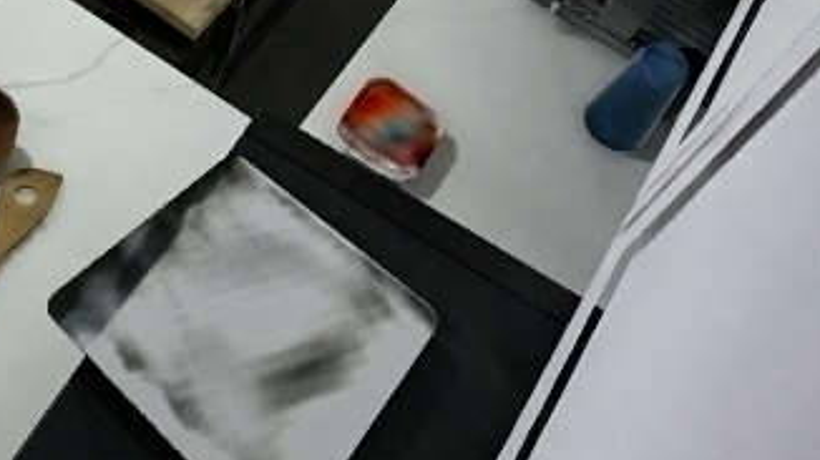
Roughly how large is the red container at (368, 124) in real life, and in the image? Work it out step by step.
True span ≈ 10.6 cm
Opposite edges: (352, 103), (429, 154)
Apparent span = √((429 - 352)² + (154 - 103)²) = 92 px
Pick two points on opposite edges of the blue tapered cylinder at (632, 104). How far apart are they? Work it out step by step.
True span ≈ 14.9 cm
Opposite edges: (597, 140), (683, 54)
Apparent span = √((683 - 597)² + (140 - 54)²) = 122 px
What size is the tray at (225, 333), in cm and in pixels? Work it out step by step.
True span ≈ 22.8 cm
Opposite edges: (144, 221), (361, 438)
Apparent span = √((361 - 144)² + (438 - 221)²) = 307 px
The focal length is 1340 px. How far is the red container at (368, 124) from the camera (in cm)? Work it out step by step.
Distance from the camera = focal length × true span / apparent span = 1340 × 10.6 / 92 = 154.4 cm
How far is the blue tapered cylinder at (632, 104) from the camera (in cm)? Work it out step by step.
Distance from the camera = focal length × true span / apparent span = 1340 × 14.9 / 122 = 163.7 cm
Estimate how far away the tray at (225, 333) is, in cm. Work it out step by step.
Distance from the camera = focal length × true span / apparent span = 1340 × 22.8 / 307 = 99.5 cm
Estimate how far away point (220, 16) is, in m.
1.946
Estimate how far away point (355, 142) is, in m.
1.512
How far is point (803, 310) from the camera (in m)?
0.553
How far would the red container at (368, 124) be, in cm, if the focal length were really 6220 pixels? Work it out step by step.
Distance from the camera = focal length × true span / apparent span = 6220 × 10.6 / 92 = 716.7 cm
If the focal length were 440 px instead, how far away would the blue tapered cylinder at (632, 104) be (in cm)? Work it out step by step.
Distance from the camera = focal length × true span / apparent span = 440 × 14.9 / 122 = 53.7 cm
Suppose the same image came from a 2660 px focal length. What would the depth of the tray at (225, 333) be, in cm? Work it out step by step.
Distance from the camera = focal length × true span / apparent span = 2660 × 22.8 / 307 = 197.6 cm
